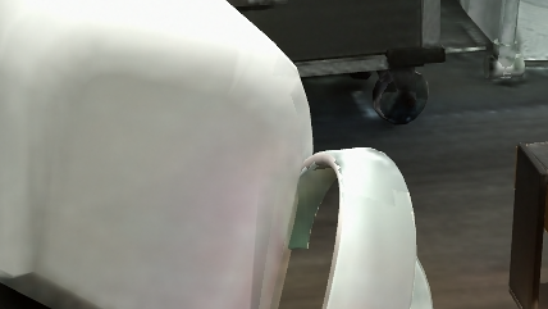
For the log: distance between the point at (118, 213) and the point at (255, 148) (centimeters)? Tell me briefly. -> Just about 3.3 centimeters.
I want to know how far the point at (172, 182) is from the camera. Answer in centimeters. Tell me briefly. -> I'd say 31.9 centimeters.
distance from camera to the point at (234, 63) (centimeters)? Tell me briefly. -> The point at (234, 63) sits about 31.2 centimeters away.
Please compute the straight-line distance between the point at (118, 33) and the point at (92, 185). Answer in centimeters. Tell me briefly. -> The distance is about 3.4 centimeters.
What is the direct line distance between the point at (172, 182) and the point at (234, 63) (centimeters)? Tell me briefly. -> Approximately 3.0 centimeters.
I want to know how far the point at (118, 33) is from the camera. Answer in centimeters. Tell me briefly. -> I'd estimate 30.5 centimeters.
